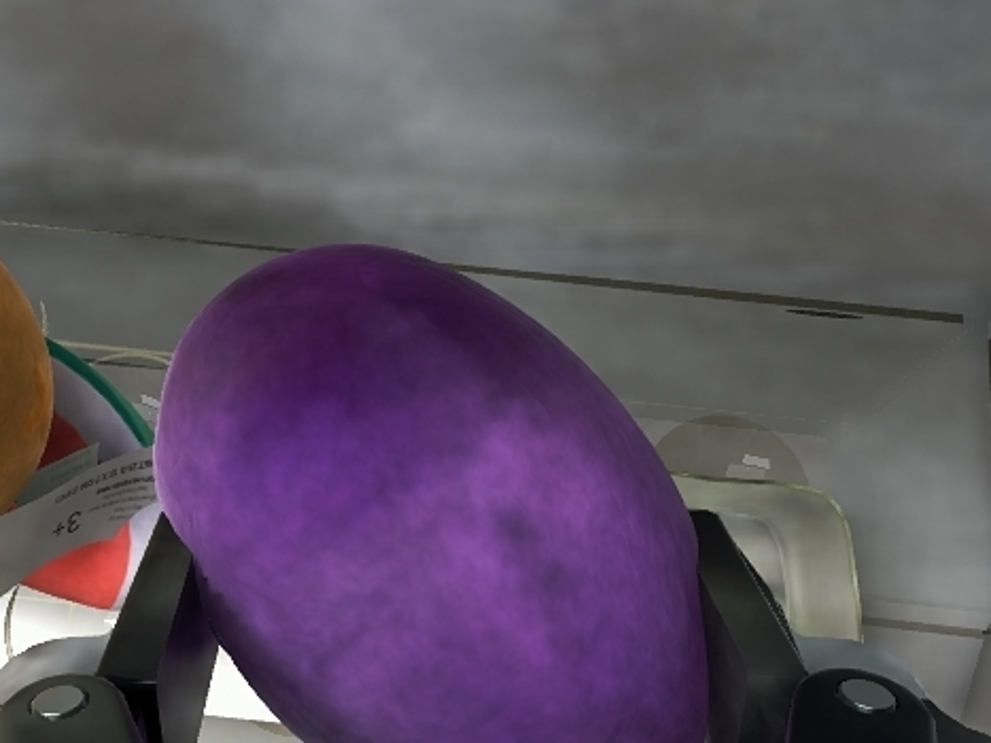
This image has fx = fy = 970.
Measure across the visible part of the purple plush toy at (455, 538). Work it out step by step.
Real size: about 5.7 cm
Edges: (252, 691), (627, 410)
Apparent size = sqrt((627 - 252)^2 + (691 - 410)^2) = 469 px
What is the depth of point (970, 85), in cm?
18.9
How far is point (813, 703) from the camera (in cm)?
9.0
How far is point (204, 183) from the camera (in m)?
0.26
